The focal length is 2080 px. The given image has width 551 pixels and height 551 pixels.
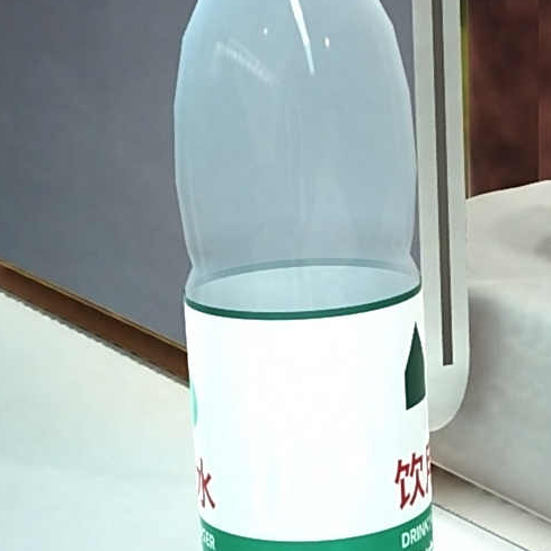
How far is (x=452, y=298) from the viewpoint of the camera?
68.7 centimetres

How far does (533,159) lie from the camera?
100.3 centimetres

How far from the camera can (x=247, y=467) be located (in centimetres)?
48.9

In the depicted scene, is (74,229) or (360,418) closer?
(360,418)

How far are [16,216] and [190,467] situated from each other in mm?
292

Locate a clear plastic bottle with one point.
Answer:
(267, 440)

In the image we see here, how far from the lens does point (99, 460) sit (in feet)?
2.592

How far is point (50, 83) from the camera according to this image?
0.963m

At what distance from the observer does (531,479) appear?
0.695m

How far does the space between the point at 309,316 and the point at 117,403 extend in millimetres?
399

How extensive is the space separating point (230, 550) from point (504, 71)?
0.543m

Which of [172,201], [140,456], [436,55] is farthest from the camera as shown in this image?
[172,201]

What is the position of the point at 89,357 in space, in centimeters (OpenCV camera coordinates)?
(-8.4, 3.7, 94.4)

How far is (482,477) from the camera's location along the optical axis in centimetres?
72.5

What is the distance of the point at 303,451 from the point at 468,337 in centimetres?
21.8

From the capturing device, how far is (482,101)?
1.016m

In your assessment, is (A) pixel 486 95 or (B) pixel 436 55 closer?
(B) pixel 436 55

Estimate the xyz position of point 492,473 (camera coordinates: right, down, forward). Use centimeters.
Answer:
(7.5, 6.9, 71.8)
